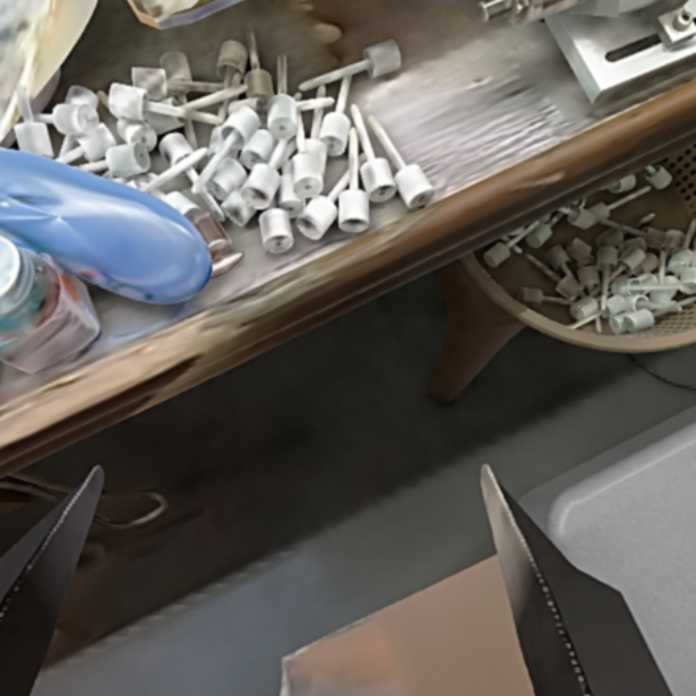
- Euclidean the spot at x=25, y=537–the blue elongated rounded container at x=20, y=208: 27.2 centimetres.
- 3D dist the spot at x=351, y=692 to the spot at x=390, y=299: 70.4 centimetres.
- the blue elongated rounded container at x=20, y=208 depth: 29.9 centimetres.
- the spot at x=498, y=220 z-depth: 36.6 centimetres.
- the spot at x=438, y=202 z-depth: 35.0 centimetres.
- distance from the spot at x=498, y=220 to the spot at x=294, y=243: 13.8 centimetres.
